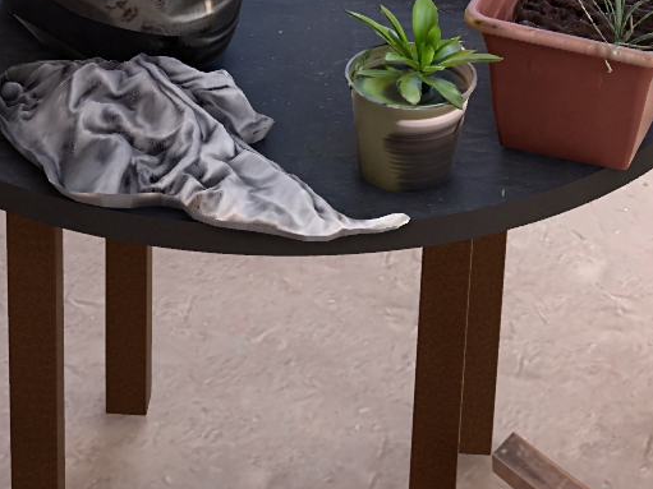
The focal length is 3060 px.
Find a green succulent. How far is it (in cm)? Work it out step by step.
Location: (435, 78)
Edge pixels: (414, 3), (441, 184)
Size in pixels = √((441 - 414)² + (184 - 3)²) = 183 px
Actual size ≈ 17.3 cm
Depth = focal length × actual size / size in pixels = 3060 × 17.3 / 183 = 289.3 cm
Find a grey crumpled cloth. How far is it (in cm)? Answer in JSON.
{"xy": [127, 152], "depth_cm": 281.7}
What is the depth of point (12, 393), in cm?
321.0
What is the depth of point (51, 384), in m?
3.206
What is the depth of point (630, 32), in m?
2.897
